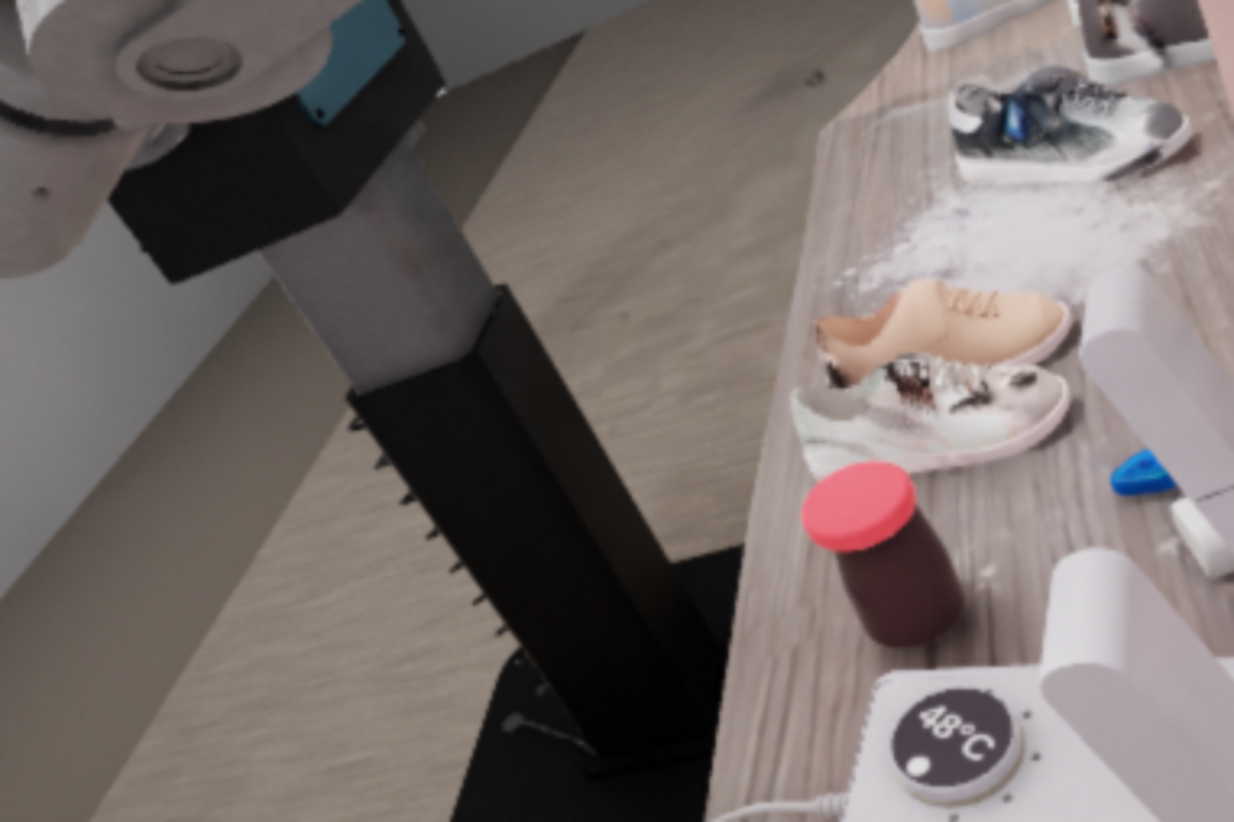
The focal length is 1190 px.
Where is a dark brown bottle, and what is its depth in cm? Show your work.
Pixel: (895, 587)
Edge pixels: (854, 608), (951, 559)
Span in pixels = √((951 − 854)² + (608 − 559)²) = 109 px
Real span ≈ 5.3 cm
Distance = focal length × real span / span in pixels = 1190 × 5.3 / 109 = 57.9 cm
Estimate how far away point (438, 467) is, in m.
1.105
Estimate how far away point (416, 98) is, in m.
1.038
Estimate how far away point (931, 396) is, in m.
0.668
